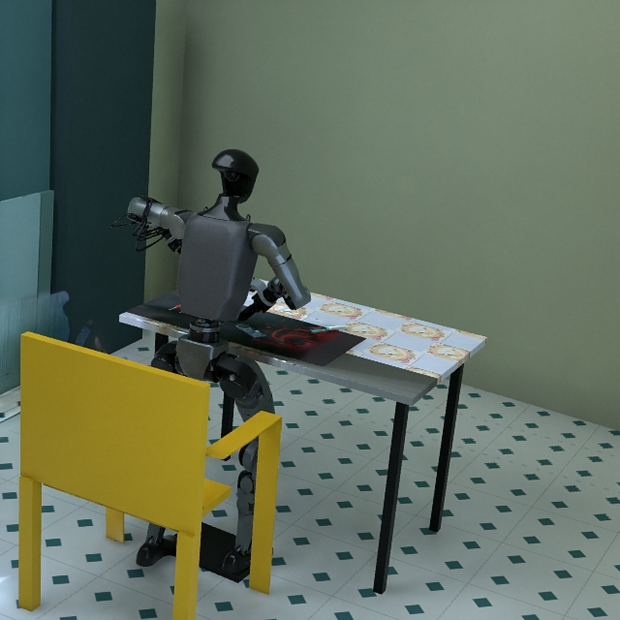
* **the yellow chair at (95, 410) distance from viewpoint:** 2.96 metres
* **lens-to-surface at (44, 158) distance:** 4.46 metres
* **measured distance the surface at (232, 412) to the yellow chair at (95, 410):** 1.25 metres
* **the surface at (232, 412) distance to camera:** 4.17 metres
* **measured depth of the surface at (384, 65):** 4.93 metres
